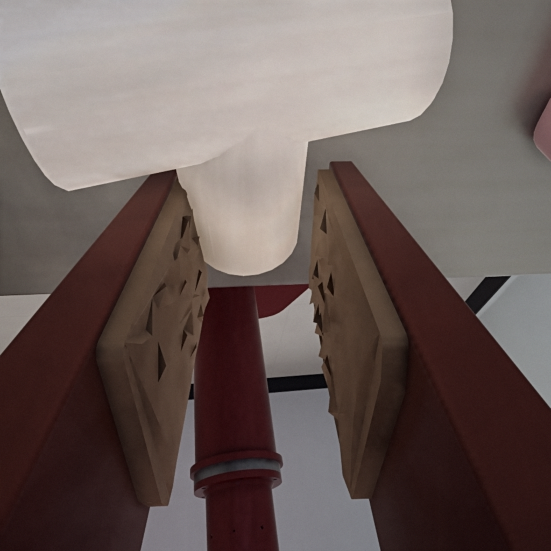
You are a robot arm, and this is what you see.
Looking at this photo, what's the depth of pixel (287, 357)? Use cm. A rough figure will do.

188 cm

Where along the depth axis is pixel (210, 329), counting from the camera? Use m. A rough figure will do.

0.72 m

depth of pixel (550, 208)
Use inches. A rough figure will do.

6 in

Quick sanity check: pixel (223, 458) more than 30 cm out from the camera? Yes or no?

yes

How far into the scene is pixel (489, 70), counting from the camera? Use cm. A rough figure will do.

11 cm

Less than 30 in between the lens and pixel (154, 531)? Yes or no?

no

